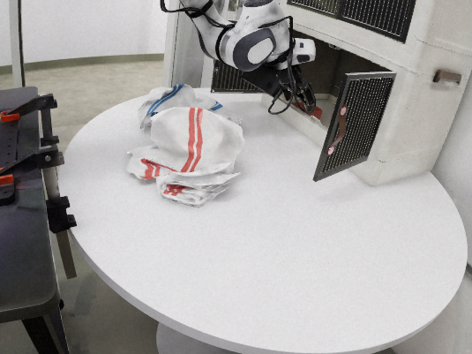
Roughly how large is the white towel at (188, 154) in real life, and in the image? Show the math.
True span ~ 16.9 cm
Opposite edges: (161, 196), (216, 114)
Span in pixels = sqrt((216 - 161)**2 + (196 - 114)**2) = 99 px
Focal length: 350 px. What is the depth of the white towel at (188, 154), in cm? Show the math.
Depth = focal length * true span / span in pixels = 350 * 16.9 / 99 = 59.7 cm
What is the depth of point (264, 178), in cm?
68.8
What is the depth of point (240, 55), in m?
0.703
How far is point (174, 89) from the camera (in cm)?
81.2
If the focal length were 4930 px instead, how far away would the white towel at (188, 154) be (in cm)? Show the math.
Depth = focal length * true span / span in pixels = 4930 * 16.9 / 99 = 841.6 cm
